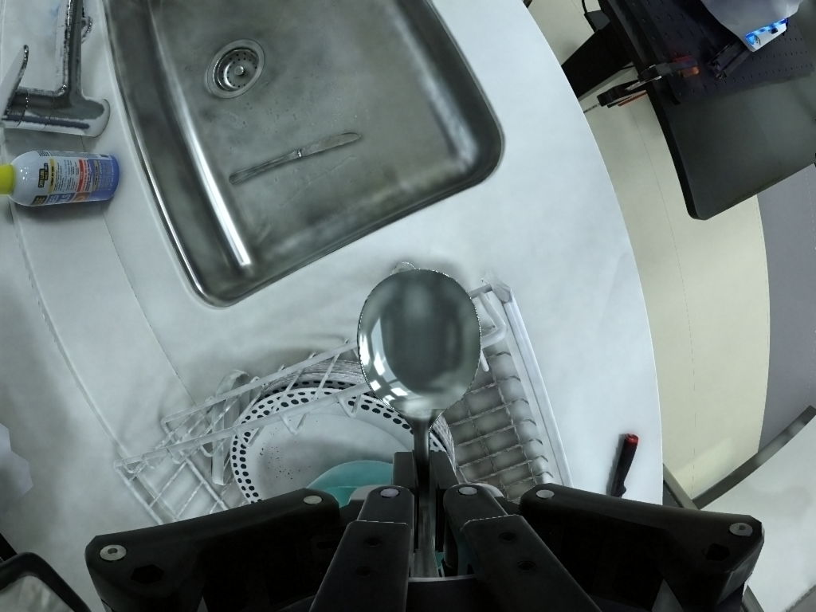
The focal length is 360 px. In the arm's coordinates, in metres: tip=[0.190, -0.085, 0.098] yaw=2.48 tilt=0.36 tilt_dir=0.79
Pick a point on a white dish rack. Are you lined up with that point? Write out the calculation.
White dish rack: pixel (504, 303)
Spot straight below the gripper: (423, 371)
Gap right in the image ≈ 0.058 m
Gap up in the image ≈ 0.027 m
Image right, in the arm's axes = (cos(yaw), sin(yaw)) = (cos(2.48), sin(2.48)) = (-0.789, 0.614)
Image up, in the arm's axes = (-sin(yaw), cos(yaw)) = (-0.614, -0.789)
Move = gap right · image right + gap up · image up = 0.058 · (-0.789, 0.614) + 0.027 · (-0.614, -0.789) = (-0.062, 0.014) m
New position = tip + move = (0.190, -0.085) + (-0.062, 0.014) = (0.128, -0.071) m
Distance to move = √((-0.062)² + 0.014²) = 0.064 m
Lined up (within 0.02 m)? 0.064 ≥ 0.02, so no
